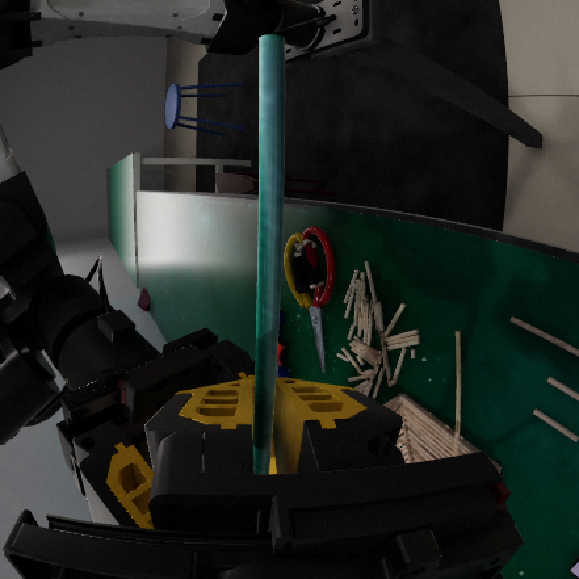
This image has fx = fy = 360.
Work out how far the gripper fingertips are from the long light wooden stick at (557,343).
Around 23.3cm, I'd say.
